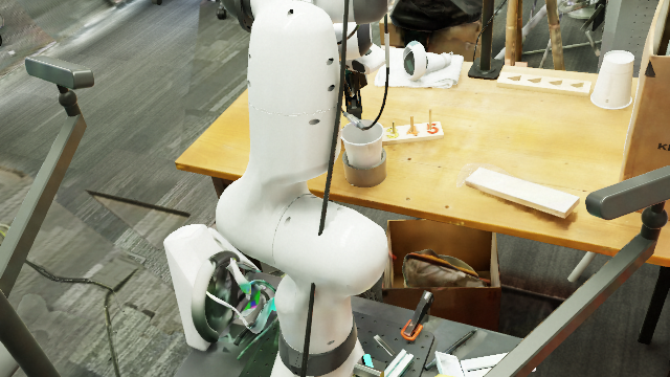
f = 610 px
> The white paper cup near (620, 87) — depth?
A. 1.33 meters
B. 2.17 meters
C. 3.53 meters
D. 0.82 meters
A
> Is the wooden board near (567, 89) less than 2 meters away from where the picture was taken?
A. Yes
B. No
A
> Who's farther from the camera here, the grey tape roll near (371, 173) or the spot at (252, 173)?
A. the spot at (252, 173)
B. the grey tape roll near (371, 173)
B
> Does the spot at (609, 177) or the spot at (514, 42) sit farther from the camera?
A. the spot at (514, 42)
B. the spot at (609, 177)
A
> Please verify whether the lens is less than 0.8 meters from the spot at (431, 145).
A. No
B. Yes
A
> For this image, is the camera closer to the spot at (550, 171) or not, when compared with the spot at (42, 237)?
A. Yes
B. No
A
